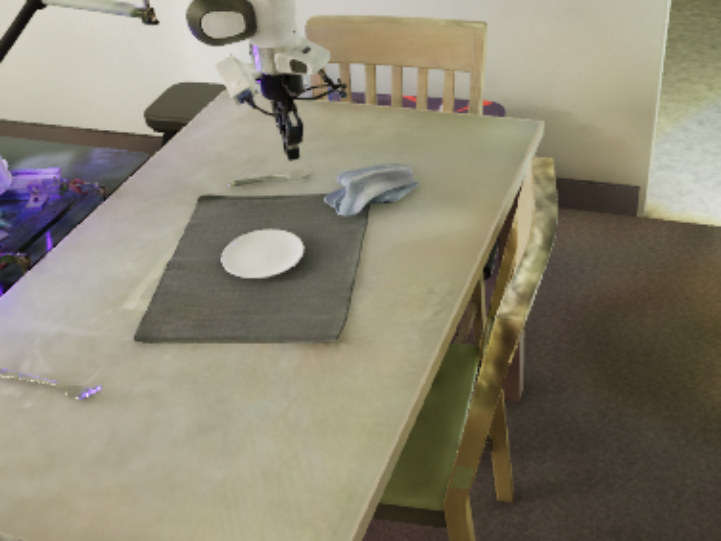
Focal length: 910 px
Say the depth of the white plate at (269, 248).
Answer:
5 ft.
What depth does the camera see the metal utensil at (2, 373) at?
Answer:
5 ft.
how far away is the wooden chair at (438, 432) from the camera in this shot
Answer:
5 ft.
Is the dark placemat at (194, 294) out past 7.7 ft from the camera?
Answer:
No.
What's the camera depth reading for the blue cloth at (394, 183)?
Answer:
6 ft.
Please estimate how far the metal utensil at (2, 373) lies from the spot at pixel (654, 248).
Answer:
7 ft.
